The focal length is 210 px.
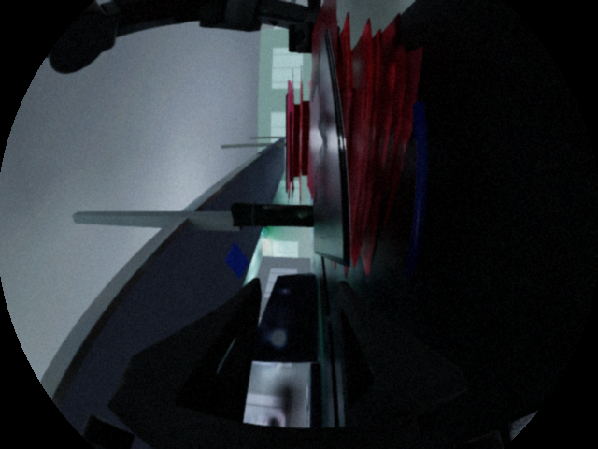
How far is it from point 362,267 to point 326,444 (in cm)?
30.9

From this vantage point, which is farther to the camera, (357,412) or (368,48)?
(368,48)

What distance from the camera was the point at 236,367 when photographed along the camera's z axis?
7.6cm

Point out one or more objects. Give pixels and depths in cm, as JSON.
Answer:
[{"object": "display panel", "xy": [323, 124], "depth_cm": 16.3}, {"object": "blue marker pen", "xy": [420, 117], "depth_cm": 12.7}]

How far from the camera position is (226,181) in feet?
2.702

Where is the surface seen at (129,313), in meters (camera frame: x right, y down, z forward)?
(-0.342, 0.180, 0.296)

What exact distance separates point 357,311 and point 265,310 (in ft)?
3.570

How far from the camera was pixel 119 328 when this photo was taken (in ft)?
0.846

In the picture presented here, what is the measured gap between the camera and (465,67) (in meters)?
0.072

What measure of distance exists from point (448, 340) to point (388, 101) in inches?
7.92

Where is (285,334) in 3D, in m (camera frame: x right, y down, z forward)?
(-0.065, 0.527, 0.908)

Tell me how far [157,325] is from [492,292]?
58.1cm

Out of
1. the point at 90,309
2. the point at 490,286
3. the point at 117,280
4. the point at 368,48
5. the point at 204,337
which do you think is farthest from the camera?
the point at 117,280

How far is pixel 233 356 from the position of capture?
79 mm

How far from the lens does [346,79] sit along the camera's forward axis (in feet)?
0.526

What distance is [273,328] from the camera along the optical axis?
936mm

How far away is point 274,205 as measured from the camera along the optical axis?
0.514m

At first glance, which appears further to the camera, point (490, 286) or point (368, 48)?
point (368, 48)
